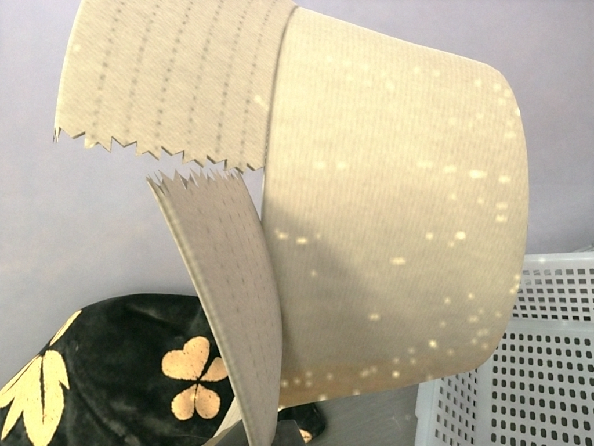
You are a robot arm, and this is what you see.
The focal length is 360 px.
> How far away does the white plastic bin seen at (426, 403) sit from the point where this was shot (metres)?
0.370
> Work out how far the beige hat seen at (422, 294) is from the camera's viewpoint. I need it in metres.
0.111
> For this image, is the camera closer to pixel (345, 378) or not, when compared with pixel (247, 269)? Write 1 for yes and 0 for no.
0
> distance camera pixel (502, 175)
I need it in metres.
0.110
> What's the depth of pixel (393, 359) in this frame (metres)?
0.122
> What's the camera depth reading for pixel (331, 344) (metres)?
0.114
> How far from the camera would you say pixel (112, 410) is (metres)?
0.392
